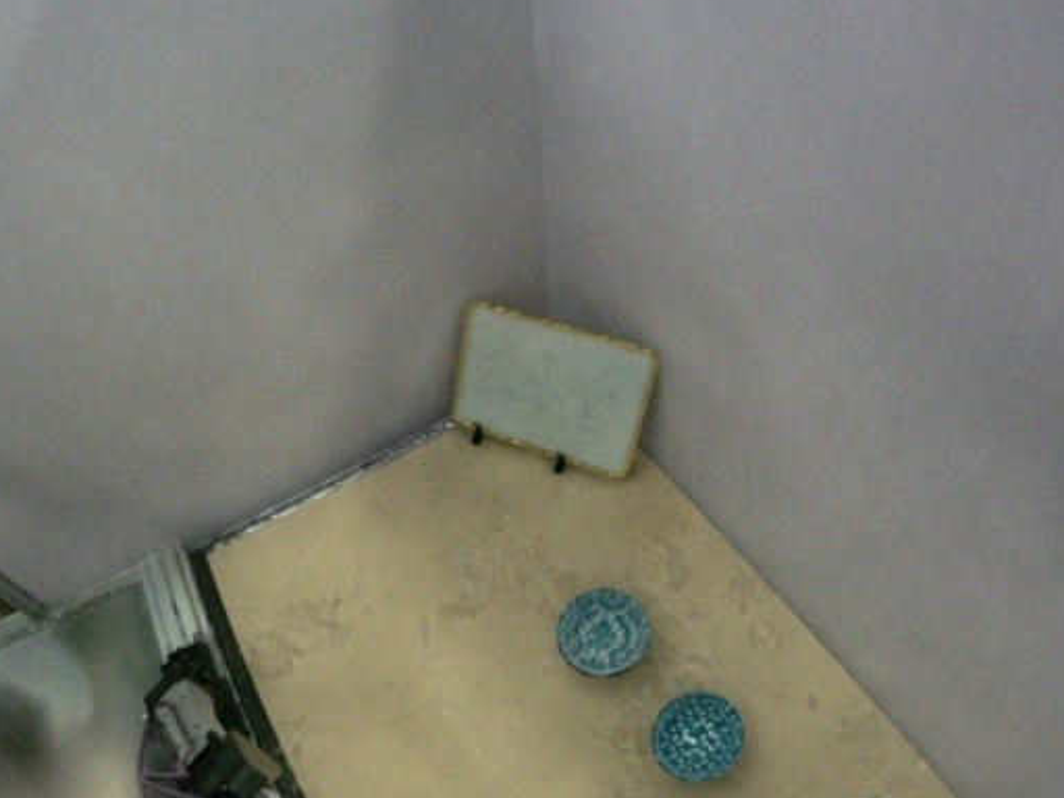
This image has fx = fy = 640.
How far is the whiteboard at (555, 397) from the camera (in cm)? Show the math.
Real size ≈ 30.7 cm
Endpoints: (457, 370), (642, 422)
Apparent size = √((642 - 457)² + (422 - 370)²) = 192 px
Depth = focal length × real size / apparent size = 640 × 30.7 / 192 = 102.3 cm
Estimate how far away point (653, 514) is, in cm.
90.9
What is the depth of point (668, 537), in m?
0.88
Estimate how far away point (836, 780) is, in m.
0.57
